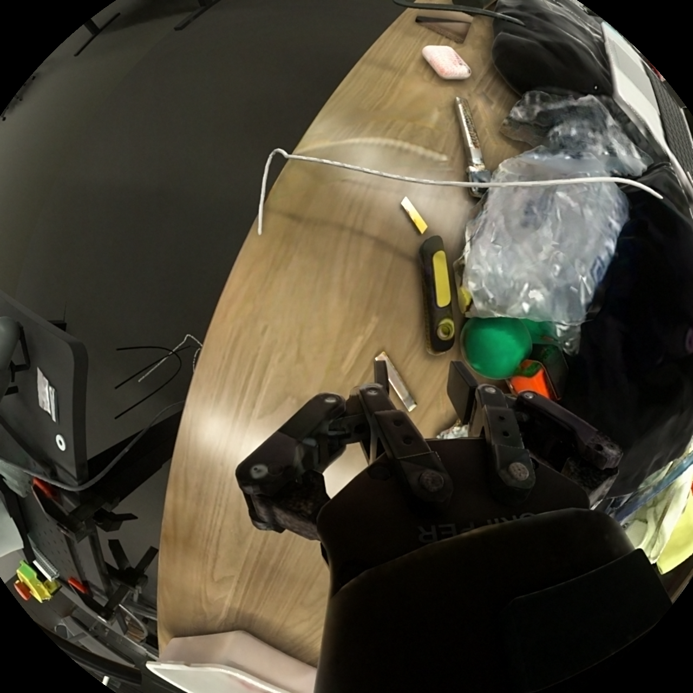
**In this picture, how far from the camera is the green ball at <485, 347>?**
214 millimeters

**In this picture, how far from the camera is the craft knife at <438, 291>?**
227 millimeters

**In this picture, how far from the camera is the surface at <567, 381>?**
193 millimeters

**In this picture, how far from the camera is the surface at <365, 111>?**
230 millimeters

**In this picture, how far from the camera is the surface at <55, 368>?**
187 millimeters

**In this picture, how far from the camera is the surface at <398, 50>?**
223 millimeters

